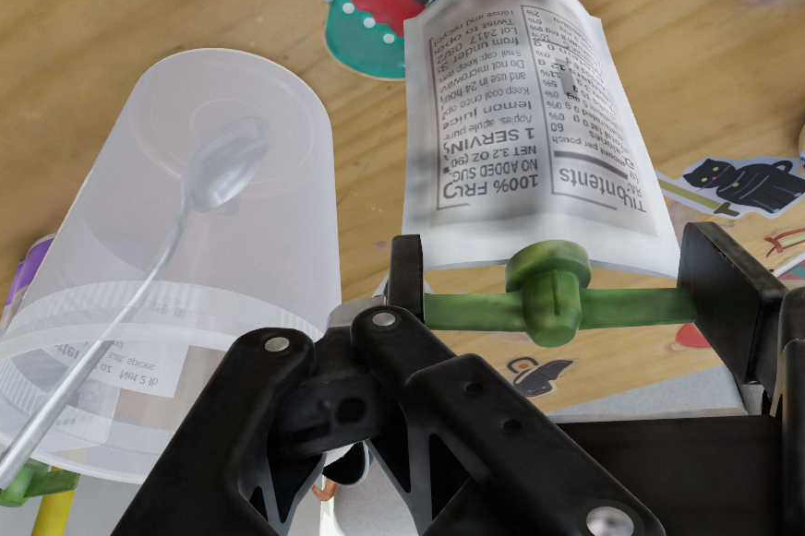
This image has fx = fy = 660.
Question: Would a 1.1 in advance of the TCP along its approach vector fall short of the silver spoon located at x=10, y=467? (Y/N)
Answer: N.

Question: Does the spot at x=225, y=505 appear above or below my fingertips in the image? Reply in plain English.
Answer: In the image, the spot at x=225, y=505 is below the fingertips.

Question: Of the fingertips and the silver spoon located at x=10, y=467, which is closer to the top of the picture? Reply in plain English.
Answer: The fingertips are closer to the top edge than the silver spoon located at x=10, y=467.

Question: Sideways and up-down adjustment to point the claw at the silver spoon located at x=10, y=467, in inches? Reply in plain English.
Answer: About 6.4 in left and 3.1 in down.

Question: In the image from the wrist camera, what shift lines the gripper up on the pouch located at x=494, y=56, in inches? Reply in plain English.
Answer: It needs 0.4 in left and 1.7 in up.

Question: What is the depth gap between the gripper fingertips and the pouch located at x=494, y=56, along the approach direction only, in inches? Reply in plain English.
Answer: 1.7 in.

